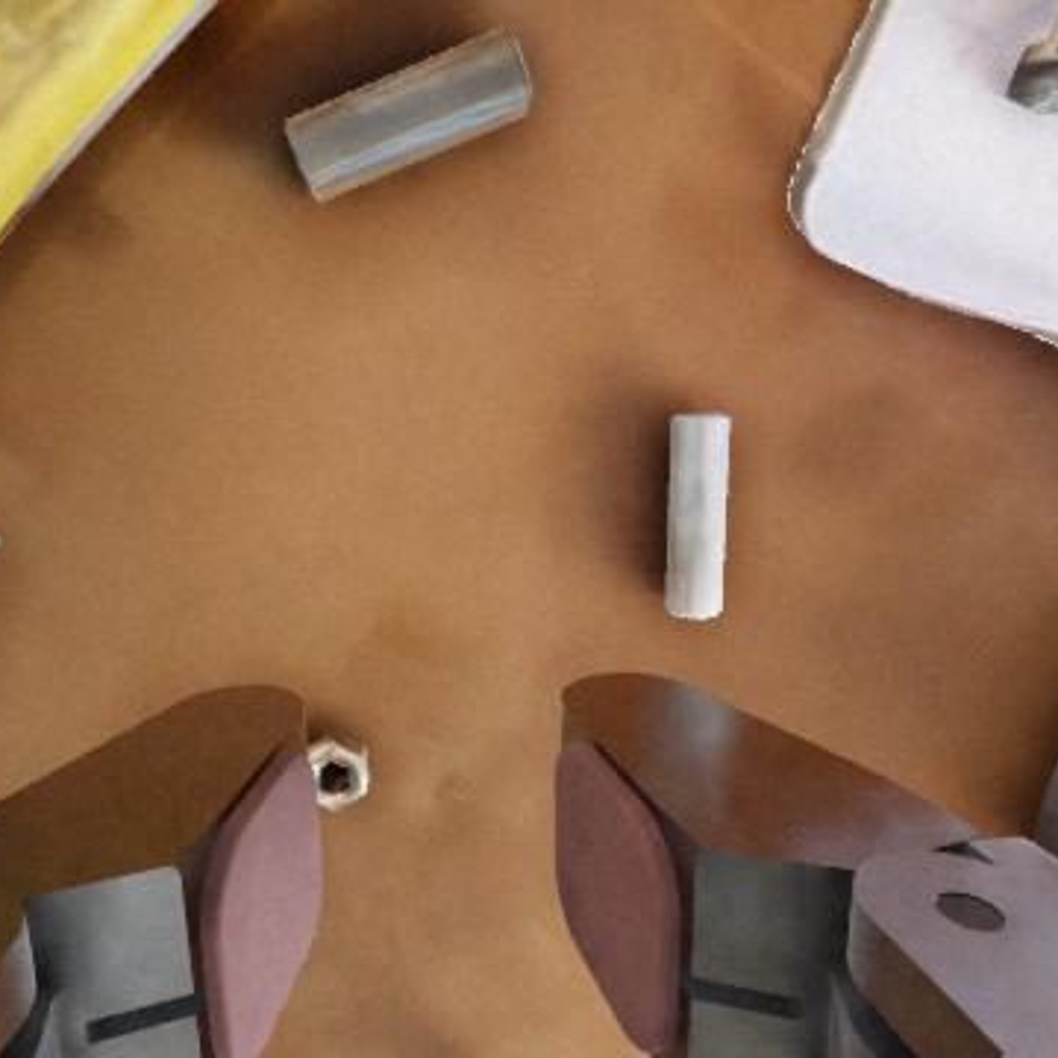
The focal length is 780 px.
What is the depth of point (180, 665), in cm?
16.3
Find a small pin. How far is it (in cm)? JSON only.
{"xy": [700, 577], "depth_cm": 14.8}
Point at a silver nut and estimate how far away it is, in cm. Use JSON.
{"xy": [354, 780], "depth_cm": 16.0}
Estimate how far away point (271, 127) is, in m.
0.143
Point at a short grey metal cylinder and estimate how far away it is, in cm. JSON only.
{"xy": [448, 92], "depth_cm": 13.1}
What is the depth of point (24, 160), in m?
0.128
